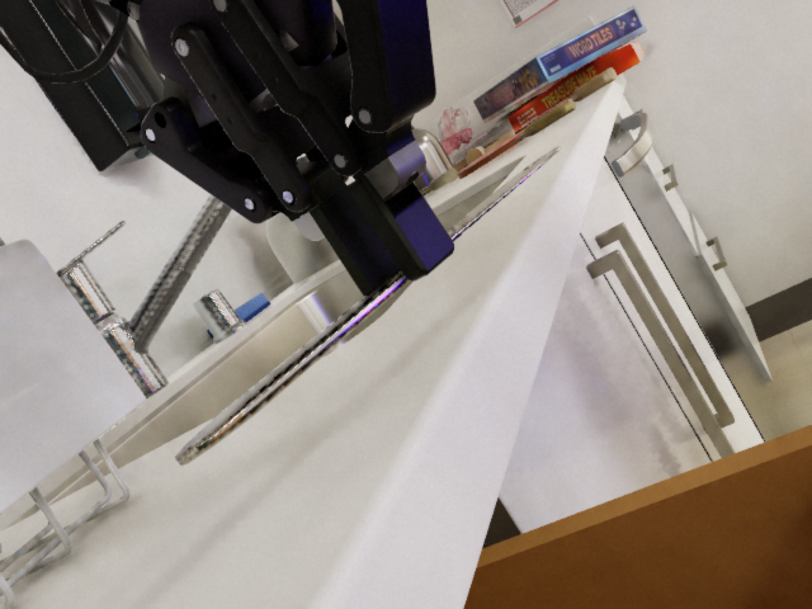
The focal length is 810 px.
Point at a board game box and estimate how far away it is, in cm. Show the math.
Location: (547, 72)
Endpoints: (477, 110), (640, 16)
Span in the image = √((640 - 477)² + (110 - 16)²) = 188 px
True span ≈ 43.3 cm
Depth = focal length × true span / span in the image = 810 × 43.3 / 188 = 186.6 cm
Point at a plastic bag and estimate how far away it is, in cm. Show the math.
Location: (453, 126)
Endpoints: (450, 107), (459, 150)
Span in the image = √((459 - 450)² + (150 - 107)²) = 44 px
True span ≈ 10.9 cm
Depth = focal length × true span / span in the image = 810 × 10.9 / 44 = 200.7 cm
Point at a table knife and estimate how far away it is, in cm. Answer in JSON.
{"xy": [256, 395], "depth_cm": 21.1}
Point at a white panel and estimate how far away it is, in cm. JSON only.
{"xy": [90, 383], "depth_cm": 37.9}
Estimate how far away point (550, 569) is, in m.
0.287
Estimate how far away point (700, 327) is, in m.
1.222
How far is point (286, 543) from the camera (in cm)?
20.9
